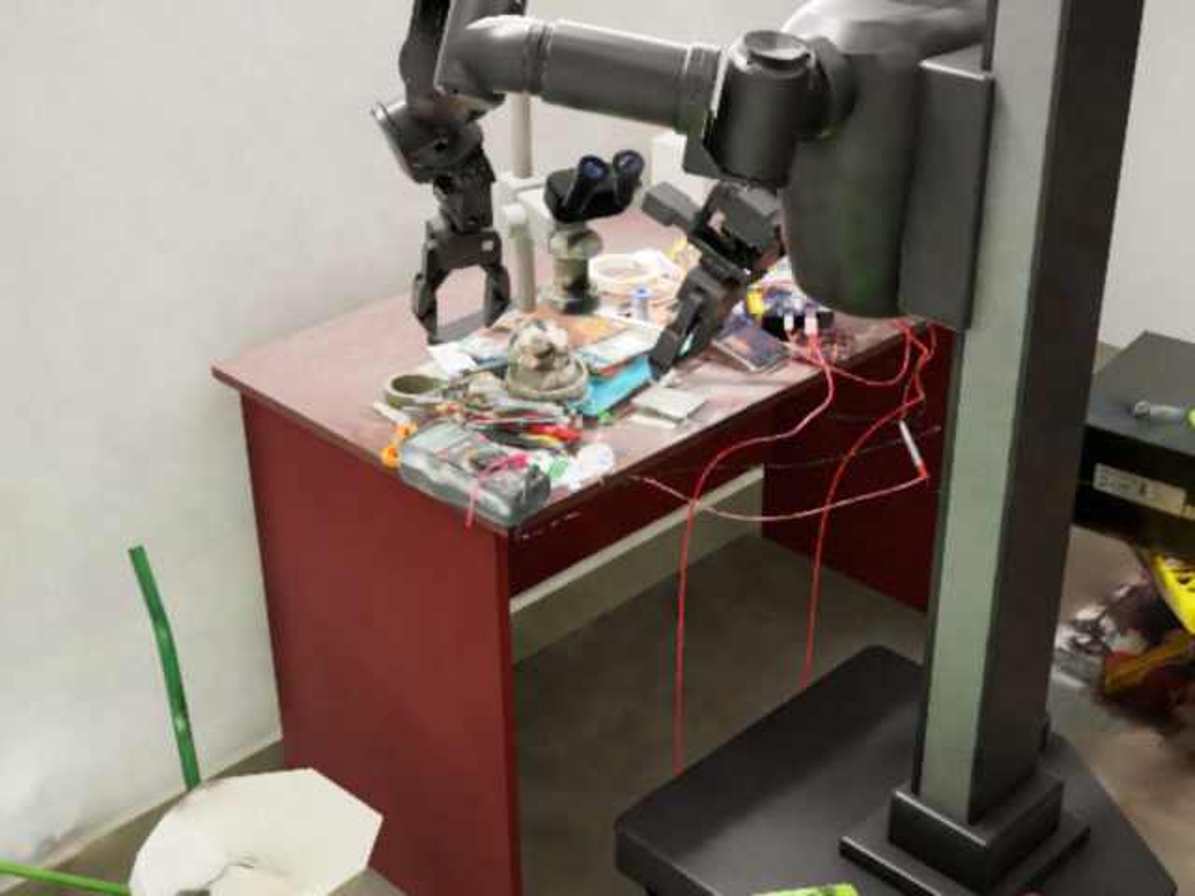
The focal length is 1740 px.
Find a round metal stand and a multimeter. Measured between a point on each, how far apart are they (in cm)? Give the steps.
Round metal stand: at (527, 385), depth ≈ 221.8 cm
Multimeter: at (434, 448), depth ≈ 204.3 cm
Difference in the image plane ≈ 13.1 cm
Depth difference = 221.8 − 204.3 = 17.5 cm
Straight-line distance = √(difference in the image plane² + depth difference²) = √(13.1² + 17.5²) = 21.9 cm
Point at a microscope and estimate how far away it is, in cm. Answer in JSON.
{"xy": [564, 219], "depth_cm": 216.5}
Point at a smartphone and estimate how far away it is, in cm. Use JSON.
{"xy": [731, 340], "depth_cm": 236.1}
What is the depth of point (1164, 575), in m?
2.53
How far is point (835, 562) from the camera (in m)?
3.33
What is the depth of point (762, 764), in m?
2.39
